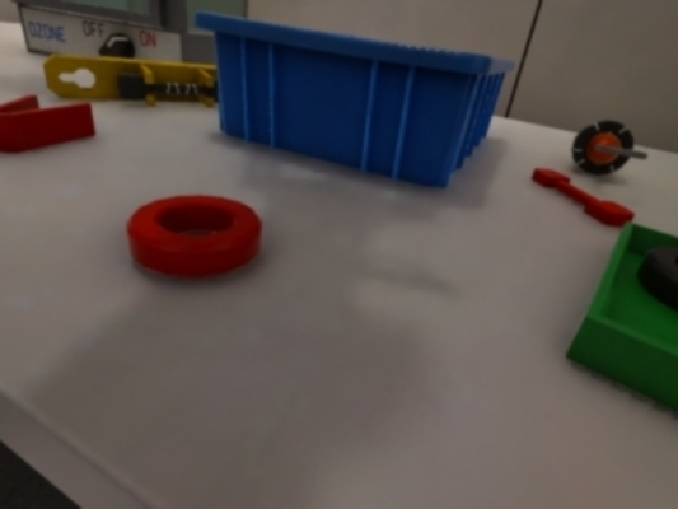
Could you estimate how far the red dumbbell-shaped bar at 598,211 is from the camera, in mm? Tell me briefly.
Roughly 220 millimeters from the viewpoint.
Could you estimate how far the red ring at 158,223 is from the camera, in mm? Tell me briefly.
Roughly 136 millimeters from the viewpoint.
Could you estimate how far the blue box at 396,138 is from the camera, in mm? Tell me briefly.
Roughly 229 millimeters from the viewpoint.
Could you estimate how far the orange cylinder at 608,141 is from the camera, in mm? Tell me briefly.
Roughly 297 millimeters from the viewpoint.
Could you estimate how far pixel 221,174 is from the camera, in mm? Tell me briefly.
Roughly 213 millimeters from the viewpoint.
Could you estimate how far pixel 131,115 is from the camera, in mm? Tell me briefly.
Roughly 301 millimeters from the viewpoint.
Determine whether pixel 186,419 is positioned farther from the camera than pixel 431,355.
No
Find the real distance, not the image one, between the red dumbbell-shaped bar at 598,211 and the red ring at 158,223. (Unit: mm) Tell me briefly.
They're about 224 millimeters apart.
